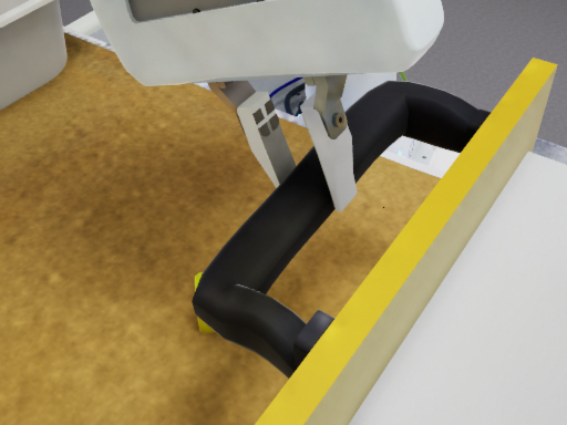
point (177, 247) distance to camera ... 58.1 centimetres.
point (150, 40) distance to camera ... 37.8 centimetres.
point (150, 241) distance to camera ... 58.7 centimetres.
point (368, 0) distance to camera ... 28.0 centimetres.
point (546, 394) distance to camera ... 34.2 centimetres.
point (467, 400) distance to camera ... 34.2 centimetres.
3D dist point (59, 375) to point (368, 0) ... 36.0 centimetres.
